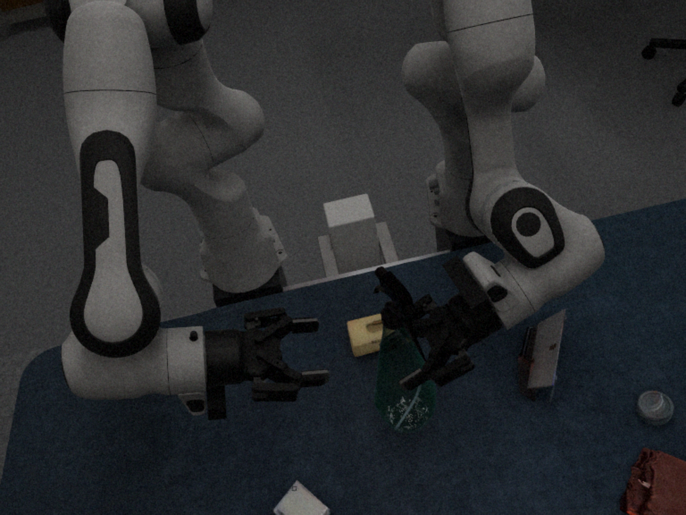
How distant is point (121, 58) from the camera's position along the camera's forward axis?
0.827m

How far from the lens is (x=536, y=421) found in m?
1.131

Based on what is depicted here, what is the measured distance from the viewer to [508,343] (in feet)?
4.078

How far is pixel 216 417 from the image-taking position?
96.0 cm

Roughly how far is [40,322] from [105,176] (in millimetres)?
1914

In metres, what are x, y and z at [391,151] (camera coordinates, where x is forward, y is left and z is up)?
(2.879, -0.200, 0.436)

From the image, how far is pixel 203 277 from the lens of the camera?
1.460 m

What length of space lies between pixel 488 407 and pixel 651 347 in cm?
30.3

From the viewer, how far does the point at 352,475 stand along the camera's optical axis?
1.114 m

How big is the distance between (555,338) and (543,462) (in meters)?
0.203

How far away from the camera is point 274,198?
109.63 inches

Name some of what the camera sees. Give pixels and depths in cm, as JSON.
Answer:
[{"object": "small round container", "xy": [652, 401], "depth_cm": 110.2}, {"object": "stand", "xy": [543, 340], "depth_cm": 119.4}]

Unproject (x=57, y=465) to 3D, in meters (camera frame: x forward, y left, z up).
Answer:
(1.208, 0.493, -0.359)

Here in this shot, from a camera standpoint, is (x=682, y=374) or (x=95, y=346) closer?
(x=95, y=346)

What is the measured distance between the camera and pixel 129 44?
0.834 meters

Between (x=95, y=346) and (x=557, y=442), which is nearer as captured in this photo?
(x=95, y=346)

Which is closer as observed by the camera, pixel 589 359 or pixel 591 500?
pixel 591 500

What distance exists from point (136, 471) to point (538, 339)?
0.722 m
